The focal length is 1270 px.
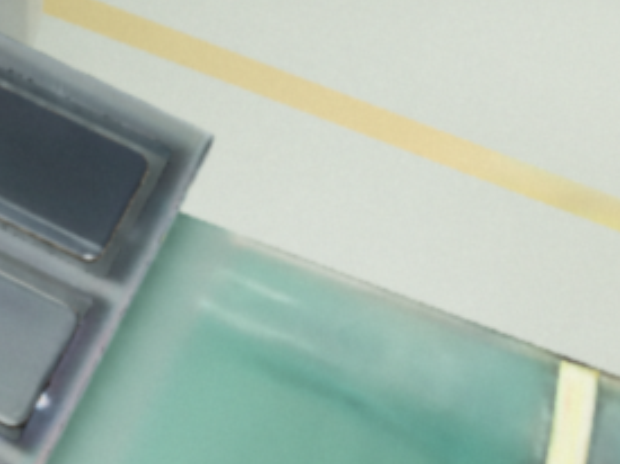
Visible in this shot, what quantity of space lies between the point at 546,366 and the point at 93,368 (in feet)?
0.84

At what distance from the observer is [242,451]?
683 mm

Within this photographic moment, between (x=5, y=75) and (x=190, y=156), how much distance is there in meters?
0.12

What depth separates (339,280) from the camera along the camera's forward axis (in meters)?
0.73

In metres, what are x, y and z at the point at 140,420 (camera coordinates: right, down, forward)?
(-0.090, 0.101, 0.678)

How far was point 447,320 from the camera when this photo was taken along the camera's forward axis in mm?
738

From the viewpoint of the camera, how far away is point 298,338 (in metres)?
0.71

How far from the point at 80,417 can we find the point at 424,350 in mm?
197

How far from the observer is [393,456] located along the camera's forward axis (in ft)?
2.30

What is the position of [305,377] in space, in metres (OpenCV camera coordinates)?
(-0.003, 0.080, 0.707)

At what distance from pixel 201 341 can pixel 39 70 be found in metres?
0.18

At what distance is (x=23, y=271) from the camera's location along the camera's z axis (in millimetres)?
690

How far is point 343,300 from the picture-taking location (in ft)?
2.39

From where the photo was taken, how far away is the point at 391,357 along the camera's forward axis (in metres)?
0.72

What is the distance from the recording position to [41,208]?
696 mm

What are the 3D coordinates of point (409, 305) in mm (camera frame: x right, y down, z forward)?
(56, 42, 737)
